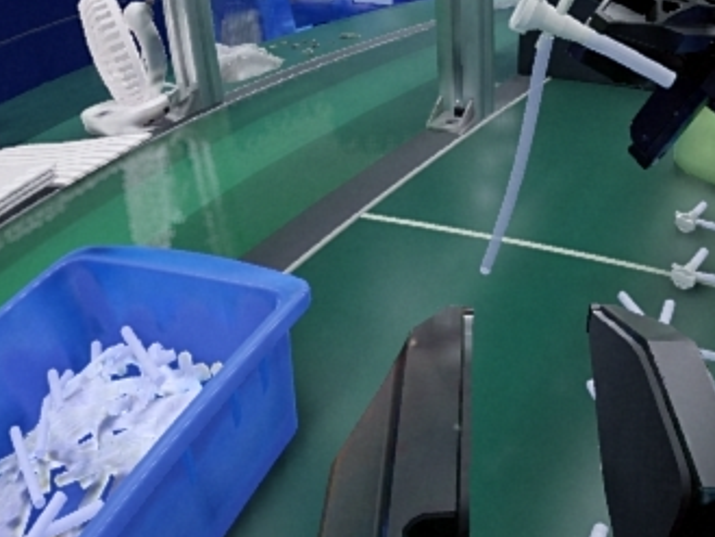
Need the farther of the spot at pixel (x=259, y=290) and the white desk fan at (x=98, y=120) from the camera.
The white desk fan at (x=98, y=120) lies farther out.
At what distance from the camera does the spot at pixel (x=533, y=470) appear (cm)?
It's roughly 21 cm from the lens.
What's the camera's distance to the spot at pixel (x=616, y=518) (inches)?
Estimated at 3 in.
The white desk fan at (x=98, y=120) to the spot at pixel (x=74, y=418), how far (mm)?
Straight line: 588 mm.
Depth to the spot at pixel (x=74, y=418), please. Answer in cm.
Approximately 23 cm.
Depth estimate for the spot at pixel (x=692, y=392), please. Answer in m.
Around 0.06 m.
